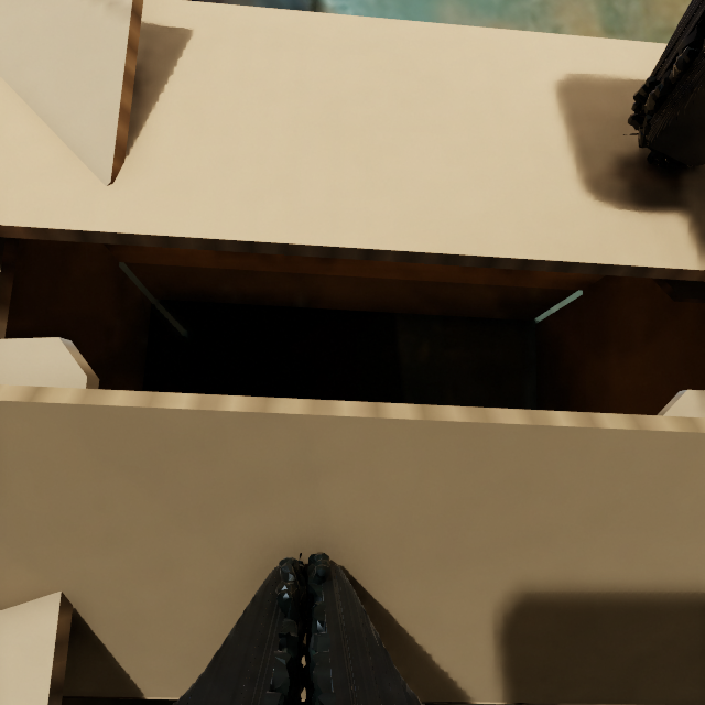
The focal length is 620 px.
The gap between the jaw tips and the spot at (x=131, y=123) is about 91 millimetres.
Looking at the spot at (x=339, y=217) and the spot at (x=154, y=248), the one closer to the robot's fingers is the spot at (x=339, y=217).
